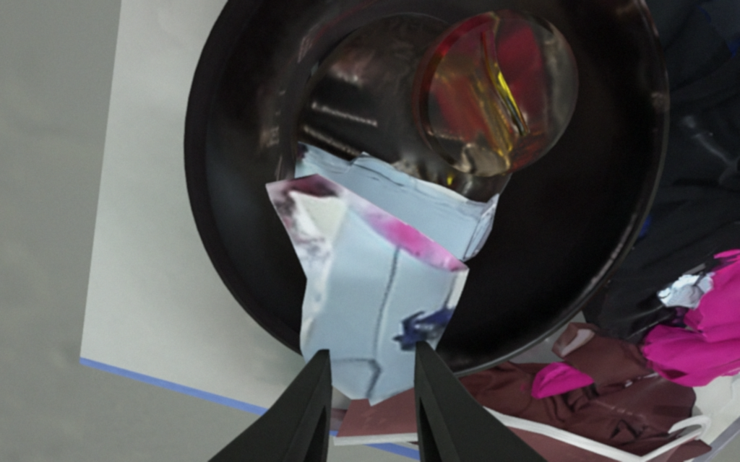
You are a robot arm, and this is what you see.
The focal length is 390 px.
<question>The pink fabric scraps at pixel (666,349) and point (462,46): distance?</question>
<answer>Roughly 246 millimetres.</answer>
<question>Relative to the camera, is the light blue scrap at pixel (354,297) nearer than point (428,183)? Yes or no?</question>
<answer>yes</answer>
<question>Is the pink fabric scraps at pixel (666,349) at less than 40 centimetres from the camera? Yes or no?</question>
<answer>yes</answer>
